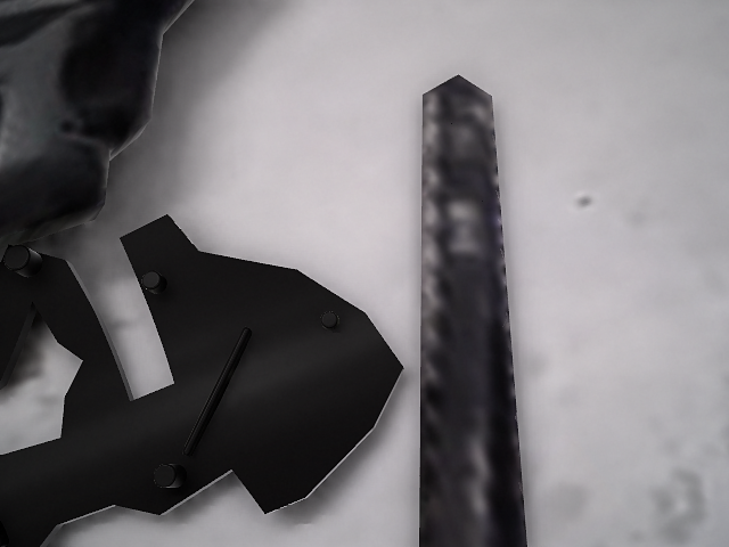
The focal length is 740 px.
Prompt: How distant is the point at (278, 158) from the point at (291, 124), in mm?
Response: 7

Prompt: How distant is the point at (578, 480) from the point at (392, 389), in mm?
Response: 29

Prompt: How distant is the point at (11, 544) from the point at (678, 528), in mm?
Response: 93

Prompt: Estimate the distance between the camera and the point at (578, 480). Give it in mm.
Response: 104

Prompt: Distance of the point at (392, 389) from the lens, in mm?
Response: 106

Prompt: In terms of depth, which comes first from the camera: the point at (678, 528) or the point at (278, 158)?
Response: point at (678, 528)

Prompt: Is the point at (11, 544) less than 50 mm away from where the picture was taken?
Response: No.

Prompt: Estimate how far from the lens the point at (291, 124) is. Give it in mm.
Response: 126

